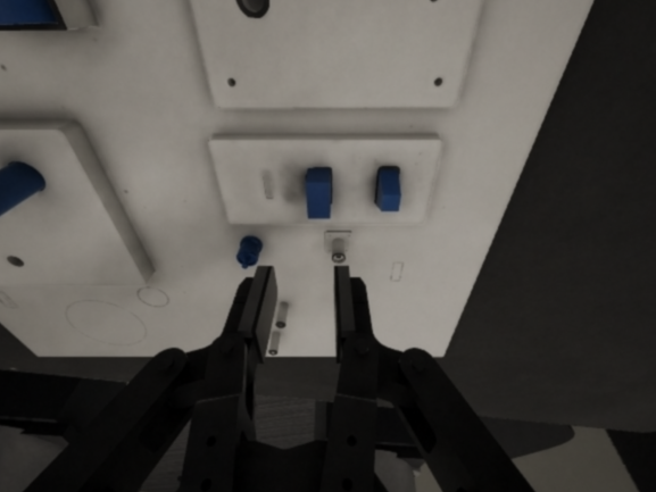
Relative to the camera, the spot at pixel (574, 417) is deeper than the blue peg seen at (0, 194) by 249mm.
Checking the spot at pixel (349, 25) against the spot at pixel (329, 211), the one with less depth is the spot at pixel (349, 25).
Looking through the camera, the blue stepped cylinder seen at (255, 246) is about 194mm away.
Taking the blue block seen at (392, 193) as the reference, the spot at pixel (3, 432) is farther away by 242mm.
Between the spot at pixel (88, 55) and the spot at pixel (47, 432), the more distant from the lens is the spot at pixel (47, 432).
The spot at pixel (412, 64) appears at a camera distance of 127mm.
